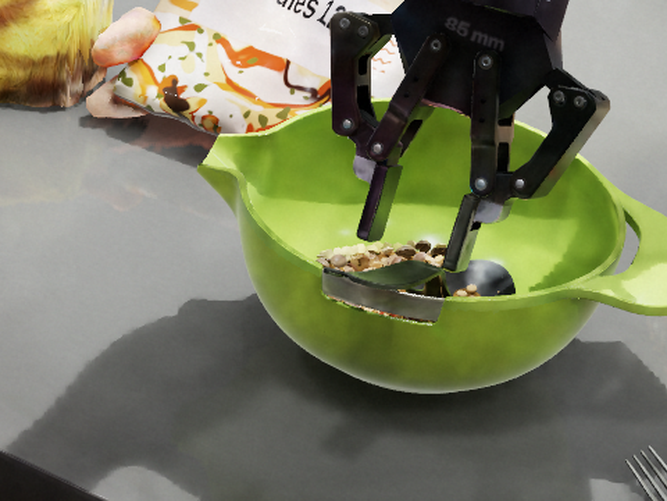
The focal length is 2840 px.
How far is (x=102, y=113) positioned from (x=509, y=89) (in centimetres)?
33.8

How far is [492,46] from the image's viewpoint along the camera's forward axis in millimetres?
1323

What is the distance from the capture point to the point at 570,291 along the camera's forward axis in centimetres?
133.4

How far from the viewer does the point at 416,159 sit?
148.1cm

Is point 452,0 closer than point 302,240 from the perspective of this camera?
Yes

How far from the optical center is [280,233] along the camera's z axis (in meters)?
1.45

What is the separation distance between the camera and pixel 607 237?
4.631 feet

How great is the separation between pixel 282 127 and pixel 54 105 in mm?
218

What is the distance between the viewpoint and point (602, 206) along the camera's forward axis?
142.0 centimetres

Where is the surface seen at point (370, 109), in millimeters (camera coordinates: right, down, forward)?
(18, -68, 1367)

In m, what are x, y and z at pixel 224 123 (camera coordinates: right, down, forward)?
(-0.059, -0.069, 1.548)

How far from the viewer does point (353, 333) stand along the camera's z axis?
1334 millimetres

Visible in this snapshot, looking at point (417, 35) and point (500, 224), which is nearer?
point (417, 35)

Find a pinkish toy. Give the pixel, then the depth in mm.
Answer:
[125, 32], 1568 mm

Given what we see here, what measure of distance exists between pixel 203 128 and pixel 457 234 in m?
0.26

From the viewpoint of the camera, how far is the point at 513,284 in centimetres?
145.0

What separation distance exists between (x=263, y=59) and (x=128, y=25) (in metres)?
0.08

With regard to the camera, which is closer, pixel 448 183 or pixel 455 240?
pixel 455 240
